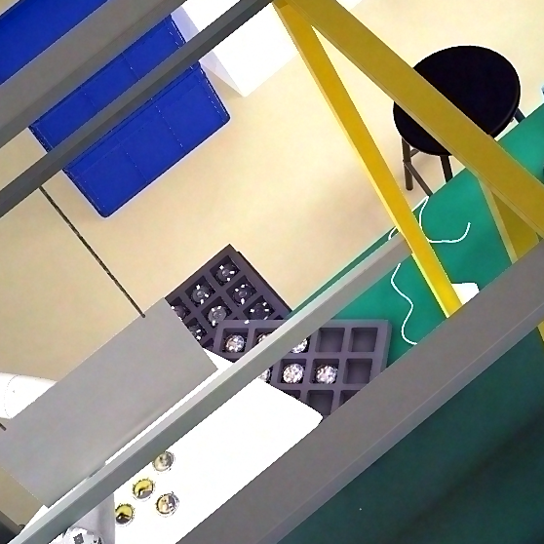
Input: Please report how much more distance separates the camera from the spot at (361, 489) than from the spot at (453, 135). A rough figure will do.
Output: Roughly 1.2 m
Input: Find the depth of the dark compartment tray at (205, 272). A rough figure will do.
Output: Roughly 4.1 m
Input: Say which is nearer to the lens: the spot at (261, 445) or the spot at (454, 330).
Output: The spot at (454, 330)
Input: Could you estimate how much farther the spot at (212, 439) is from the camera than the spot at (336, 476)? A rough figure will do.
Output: Roughly 1.5 m
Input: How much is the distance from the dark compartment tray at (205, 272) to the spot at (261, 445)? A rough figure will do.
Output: Roughly 0.6 m
